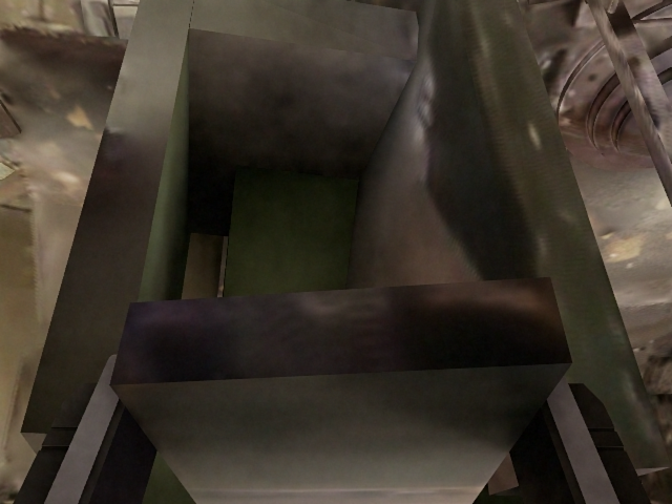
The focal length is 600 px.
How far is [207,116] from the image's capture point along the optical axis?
3.037 ft

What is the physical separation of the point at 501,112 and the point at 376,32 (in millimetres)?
313

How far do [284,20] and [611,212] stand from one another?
890 millimetres

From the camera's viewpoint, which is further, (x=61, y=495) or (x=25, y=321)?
(x=25, y=321)

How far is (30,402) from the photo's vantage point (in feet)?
1.610

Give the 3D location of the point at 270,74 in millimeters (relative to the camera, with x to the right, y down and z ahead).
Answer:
(-94, -256, 861)

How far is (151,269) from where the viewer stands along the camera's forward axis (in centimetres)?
64.7

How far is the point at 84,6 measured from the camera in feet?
2.911

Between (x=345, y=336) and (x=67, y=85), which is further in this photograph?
(x=67, y=85)

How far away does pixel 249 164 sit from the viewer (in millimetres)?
1019

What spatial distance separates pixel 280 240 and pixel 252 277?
0.083m

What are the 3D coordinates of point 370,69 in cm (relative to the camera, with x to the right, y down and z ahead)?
(4.9, -26.1, 85.8)

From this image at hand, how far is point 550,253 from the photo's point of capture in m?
0.520

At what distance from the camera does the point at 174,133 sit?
750mm

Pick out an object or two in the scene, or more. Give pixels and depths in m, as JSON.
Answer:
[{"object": "dark rectangular block", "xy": [435, 390], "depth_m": 0.098}]

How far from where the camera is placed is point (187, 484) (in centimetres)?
14.1

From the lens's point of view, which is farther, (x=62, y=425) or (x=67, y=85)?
(x=67, y=85)

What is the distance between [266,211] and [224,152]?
123mm
